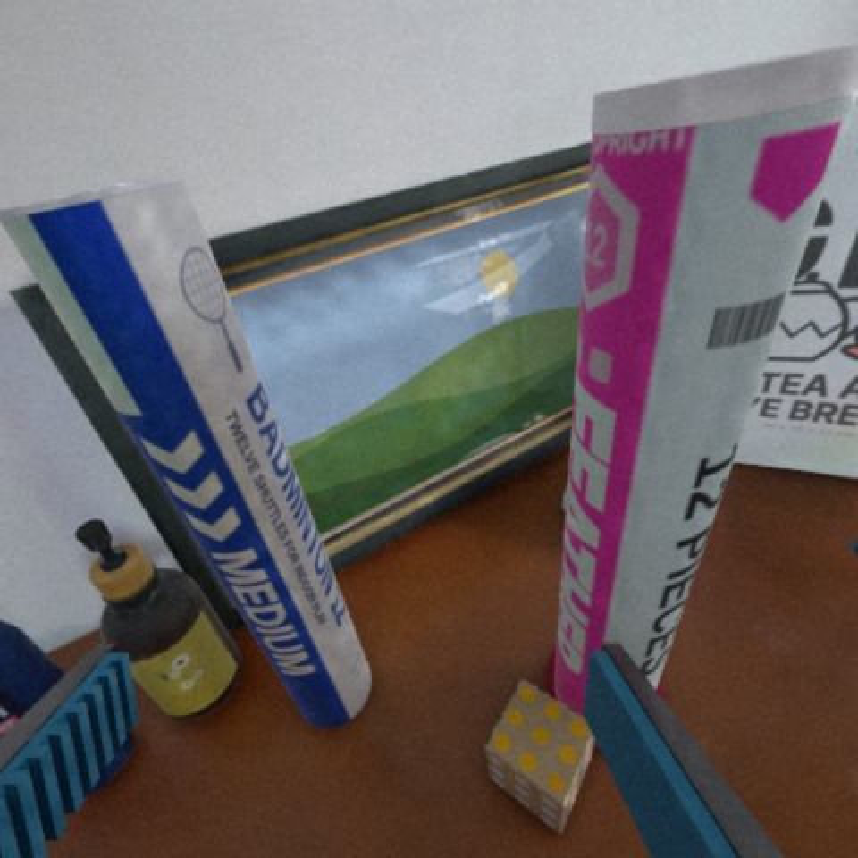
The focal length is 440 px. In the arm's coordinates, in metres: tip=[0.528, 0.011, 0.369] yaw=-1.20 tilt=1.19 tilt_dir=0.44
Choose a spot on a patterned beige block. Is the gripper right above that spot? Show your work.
Patterned beige block: pixel (531, 760)
Where the gripper would land: below the picture
Gap right in the picture ~ 0.052 m
Gap up in the picture ~ 0.069 m
Picture right, in the arm's axes = (cos(yaw), sin(yaw)) = (cos(-1.20), sin(-1.20)) = (0.362, -0.932)
Picture up, in the arm's axes = (-sin(yaw), cos(yaw)) = (0.932, 0.362)
Move = gap right * picture right + gap up * picture up = 0.052 * (0.362, -0.932) + 0.069 * (0.932, 0.362) = (0.083, -0.023) m
Target = tip + move = (0.528, 0.011) + (0.083, -0.023) = (0.611, -0.012) m
Length of the move = sqrt(0.083**2 + (-0.023)**2) = 0.086 m
Lined up (within 0.02 m)? 0.086 >= 0.02, so no
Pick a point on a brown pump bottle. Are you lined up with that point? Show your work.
Brown pump bottle: pixel (138, 594)
Where the gripper would land: below the picture
Gap right in the picture ~ -0.214 m
Gap up in the picture ~ 0.155 m
Picture right, in the arm's axes = (cos(yaw), sin(yaw)) = (cos(-1.20), sin(-1.20)) = (0.362, -0.932)
Picture up, in the arm's axes = (-sin(yaw), cos(yaw)) = (0.932, 0.362)
Move = gap right * picture right + gap up * picture up = -0.214 * (0.362, -0.932) + 0.155 * (0.932, 0.362) = (0.067, 0.256) m
Target = tip + move = (0.528, 0.011) + (0.067, 0.256) = (0.595, 0.267) m
Length of the move = sqrt(0.067**2 + 0.256**2) = 0.265 m
Lined up (within 0.02 m)? 0.265 >= 0.02, so no
